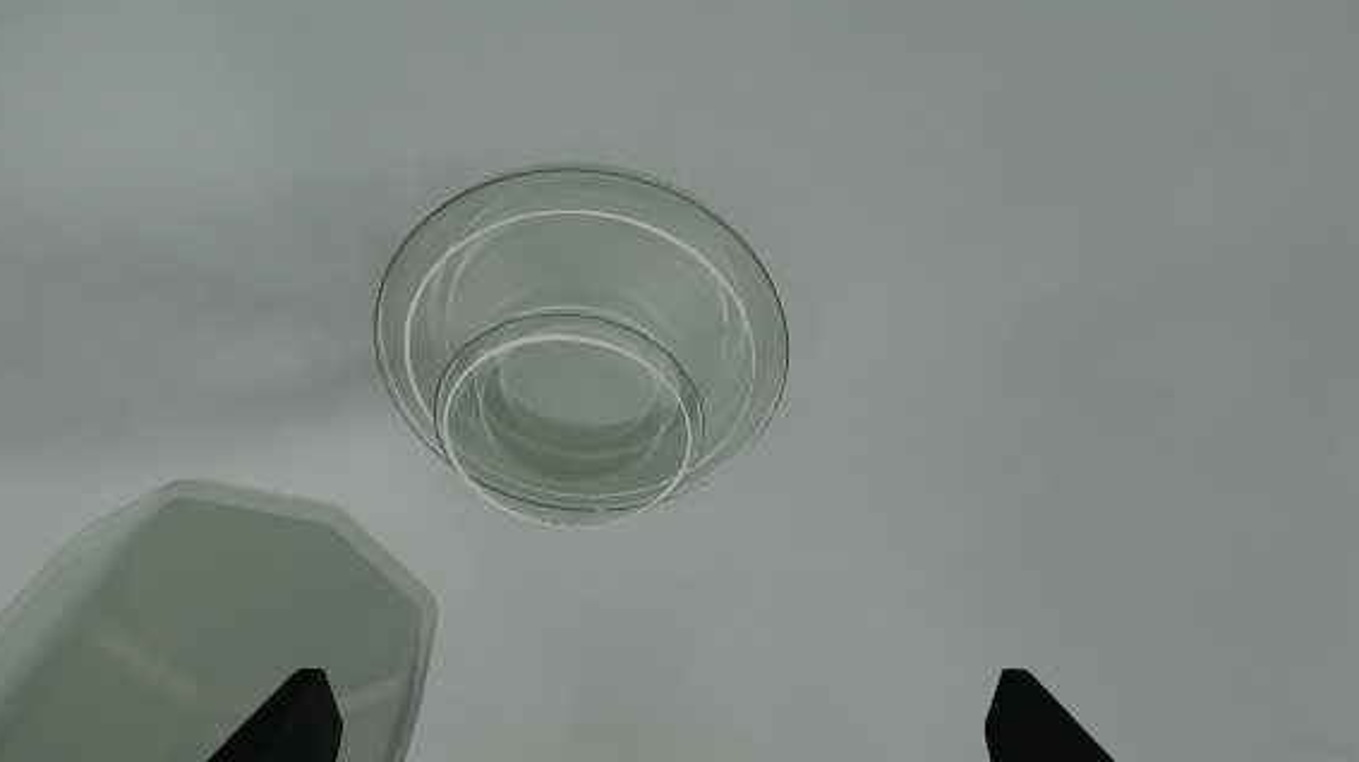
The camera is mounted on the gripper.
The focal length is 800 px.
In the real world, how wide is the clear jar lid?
around 0.093 meters
